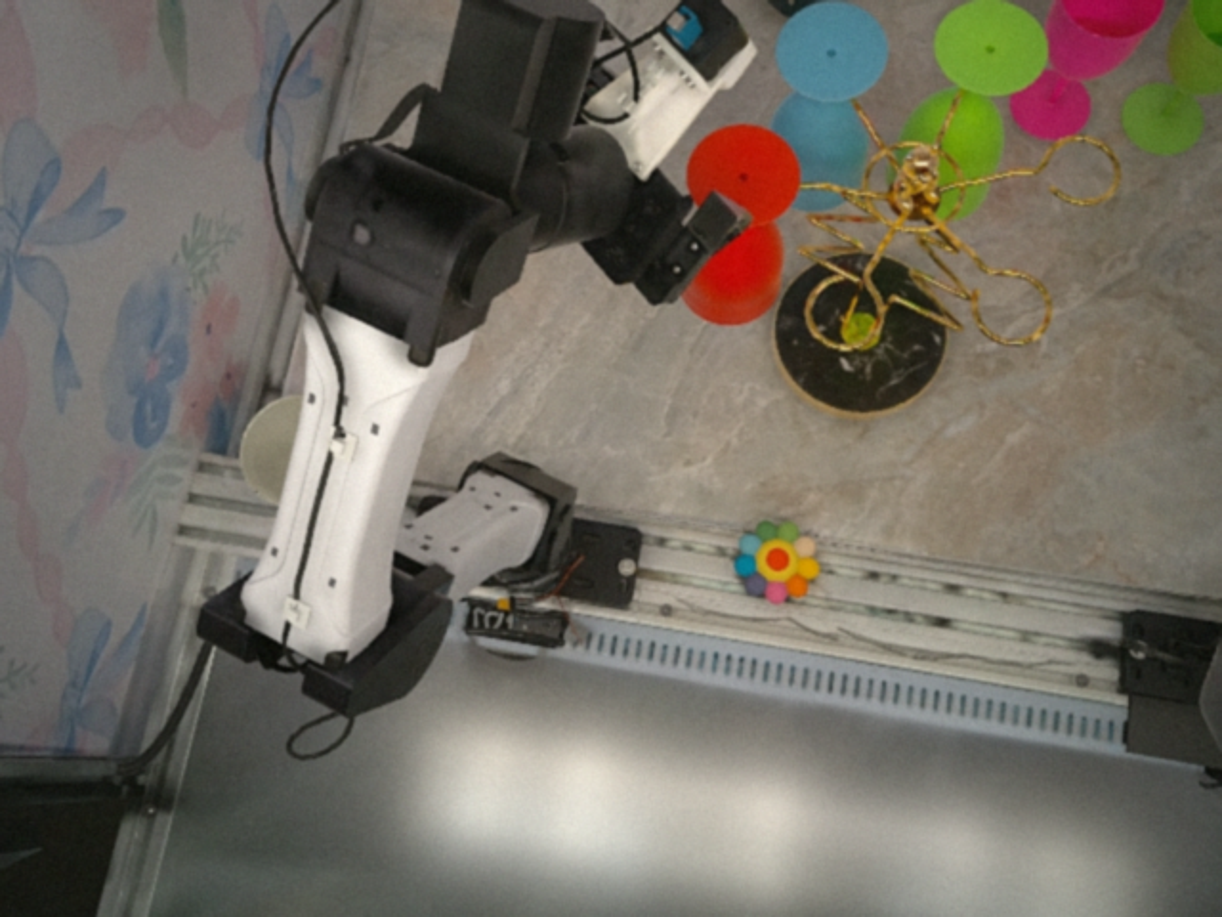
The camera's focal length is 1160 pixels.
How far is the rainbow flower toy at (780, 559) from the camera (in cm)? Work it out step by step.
True size ≈ 7.0 cm
Endpoints: (737, 572), (815, 549)
Size in the image = √((815 − 737)² + (572 − 549)²) = 81 px
Distance from the camera = focal length × true size / size in the image = 1160 × 7.0 / 81 = 100.2 cm
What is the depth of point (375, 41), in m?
1.16
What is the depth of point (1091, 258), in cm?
106.1
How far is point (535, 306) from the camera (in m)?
1.08
